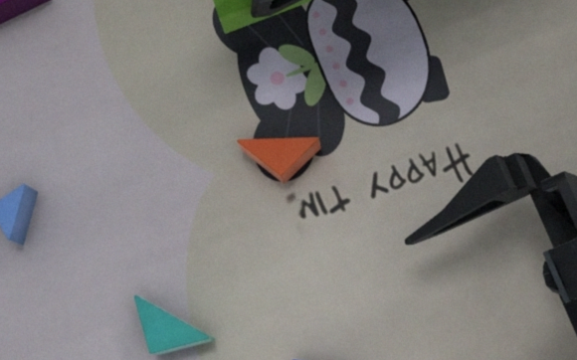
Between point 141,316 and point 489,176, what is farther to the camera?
point 141,316

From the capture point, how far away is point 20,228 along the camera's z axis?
2.170 ft

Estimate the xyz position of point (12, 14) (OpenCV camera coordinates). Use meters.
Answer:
(-0.196, -0.118, 0.702)

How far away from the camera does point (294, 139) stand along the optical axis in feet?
2.118

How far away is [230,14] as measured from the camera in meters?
0.618

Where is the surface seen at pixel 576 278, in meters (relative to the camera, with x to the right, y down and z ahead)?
(0.130, 0.045, 0.453)

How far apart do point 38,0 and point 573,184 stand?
38.9cm

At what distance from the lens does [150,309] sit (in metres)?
0.630

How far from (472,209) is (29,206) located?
0.300 metres

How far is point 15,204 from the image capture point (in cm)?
65.1

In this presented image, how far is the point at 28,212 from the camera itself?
26.37 inches

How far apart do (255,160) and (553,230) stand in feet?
0.668

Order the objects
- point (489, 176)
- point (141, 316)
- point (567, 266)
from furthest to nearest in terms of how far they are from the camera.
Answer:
point (141, 316) → point (489, 176) → point (567, 266)

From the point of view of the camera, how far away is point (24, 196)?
2.155 feet

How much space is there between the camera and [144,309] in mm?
630

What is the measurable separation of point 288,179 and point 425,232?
0.126 meters

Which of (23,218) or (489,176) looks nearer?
(489,176)
